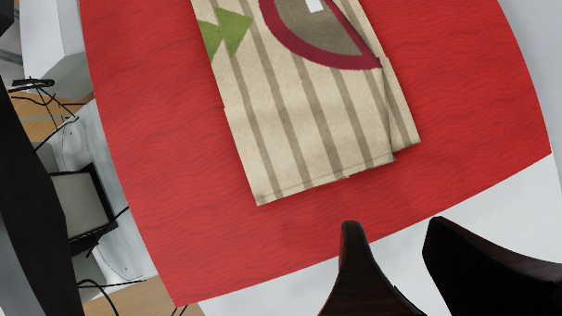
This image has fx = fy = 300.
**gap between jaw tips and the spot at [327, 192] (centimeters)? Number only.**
13.9

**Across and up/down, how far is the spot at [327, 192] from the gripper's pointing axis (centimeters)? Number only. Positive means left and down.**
0.8, 4.1

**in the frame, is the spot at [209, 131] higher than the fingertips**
yes

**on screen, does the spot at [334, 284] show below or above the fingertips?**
below

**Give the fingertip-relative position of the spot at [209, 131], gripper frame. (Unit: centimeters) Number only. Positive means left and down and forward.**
11.4, -1.1, 15.5

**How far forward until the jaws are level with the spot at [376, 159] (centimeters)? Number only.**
12.3

